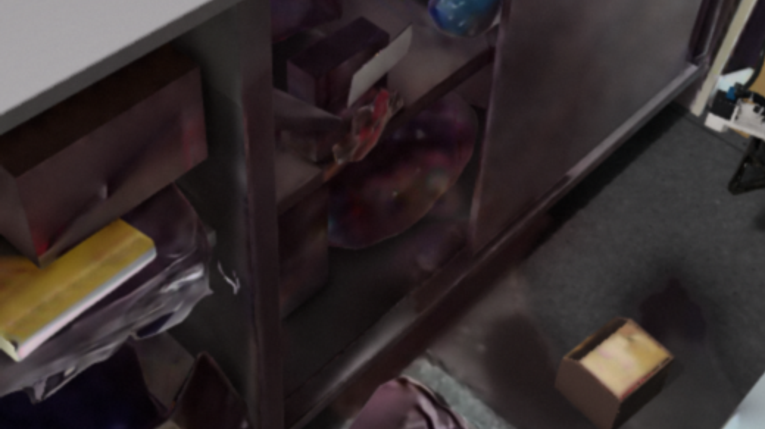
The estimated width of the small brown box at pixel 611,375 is 0.14 m.
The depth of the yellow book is 0.90 m.
